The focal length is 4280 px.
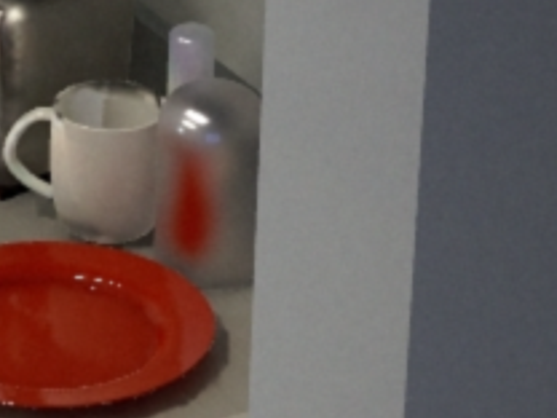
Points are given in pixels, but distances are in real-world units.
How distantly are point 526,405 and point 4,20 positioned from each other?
69.86 inches

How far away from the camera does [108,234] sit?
3522 mm

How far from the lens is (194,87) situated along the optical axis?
344.6 cm

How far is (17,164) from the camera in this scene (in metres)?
3.545

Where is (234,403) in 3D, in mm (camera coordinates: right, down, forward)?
(-34, 151, 3322)

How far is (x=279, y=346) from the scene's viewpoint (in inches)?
72.67

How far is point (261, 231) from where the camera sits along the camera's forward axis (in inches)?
72.34

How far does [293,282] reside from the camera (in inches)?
71.78

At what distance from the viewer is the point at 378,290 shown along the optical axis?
1.763 m

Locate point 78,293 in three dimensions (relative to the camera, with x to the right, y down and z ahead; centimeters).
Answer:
(-16.1, 6.8, 345.4)

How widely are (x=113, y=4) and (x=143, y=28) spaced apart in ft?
0.355

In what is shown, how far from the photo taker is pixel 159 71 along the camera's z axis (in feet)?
12.079
